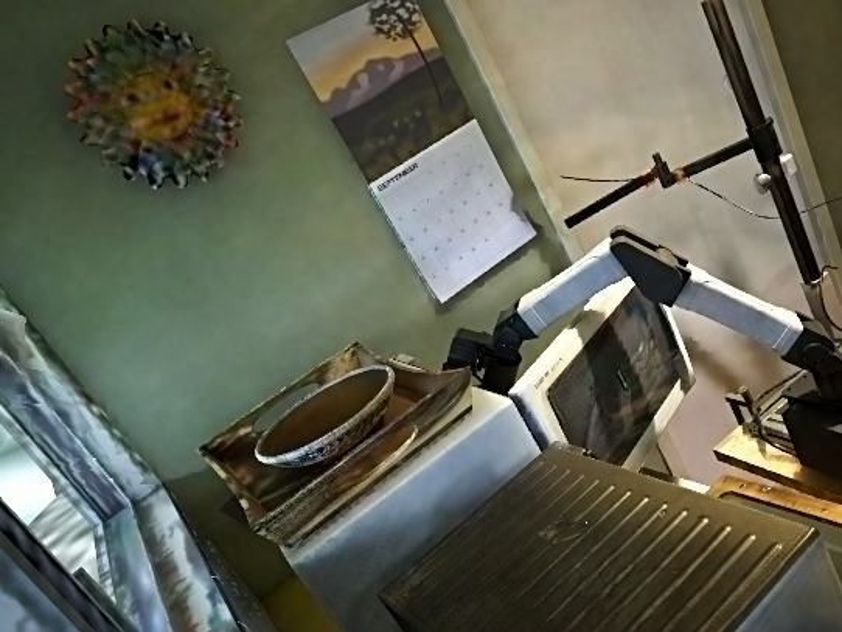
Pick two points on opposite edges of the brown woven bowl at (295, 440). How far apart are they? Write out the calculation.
Actual size ≈ 23.3 cm
Opposite edges: (263, 462), (394, 380)
Apparent size = √((394 - 263)² + (462 - 380)²) = 155 px
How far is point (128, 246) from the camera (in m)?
1.36
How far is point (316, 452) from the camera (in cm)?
109.7
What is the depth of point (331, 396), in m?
1.30
